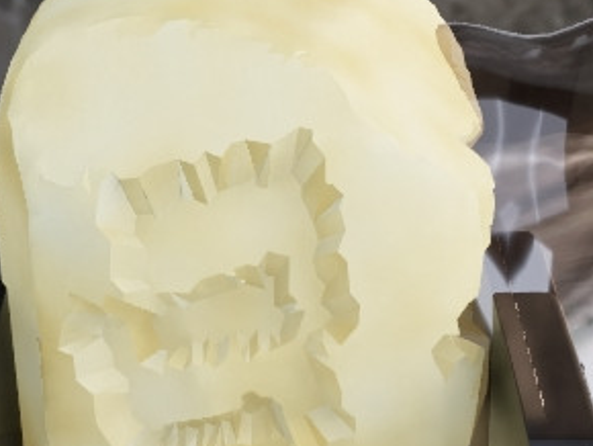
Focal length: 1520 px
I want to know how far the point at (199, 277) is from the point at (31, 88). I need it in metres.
0.021 m
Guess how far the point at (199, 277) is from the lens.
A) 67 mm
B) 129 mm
B
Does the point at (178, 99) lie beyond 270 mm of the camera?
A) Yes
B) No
B
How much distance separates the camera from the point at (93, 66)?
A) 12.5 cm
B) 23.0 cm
A
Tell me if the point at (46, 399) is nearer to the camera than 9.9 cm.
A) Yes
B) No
B
